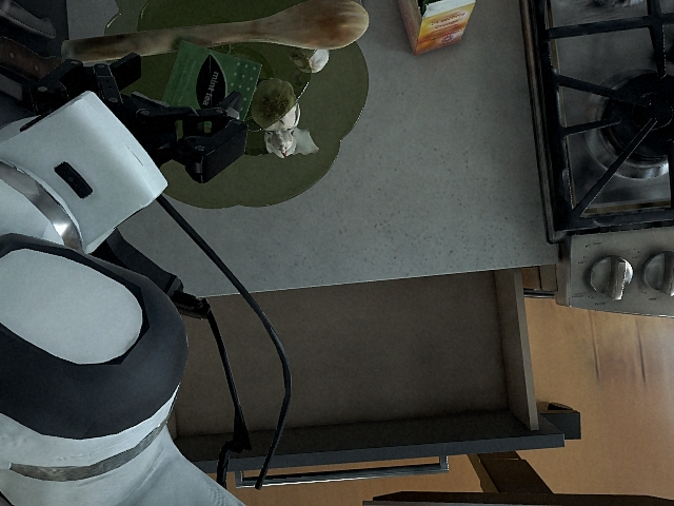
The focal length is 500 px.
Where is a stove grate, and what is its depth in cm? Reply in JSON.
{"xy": [656, 18], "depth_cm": 64.8}
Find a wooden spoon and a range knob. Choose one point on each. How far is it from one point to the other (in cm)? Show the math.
Wooden spoon: at (311, 32), depth ≈ 46.8 cm
Range knob: at (609, 271), depth ≈ 65.2 cm
Gap in the image plane ≈ 44.4 cm
Depth gap = 65.2 - 46.8 = 18.4 cm
Distance = √(gap in the image plane² + depth gap²) = √(44.4² + 18.4²) = 48.1 cm
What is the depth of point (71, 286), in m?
0.220
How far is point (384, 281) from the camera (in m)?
0.887
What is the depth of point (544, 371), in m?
1.564
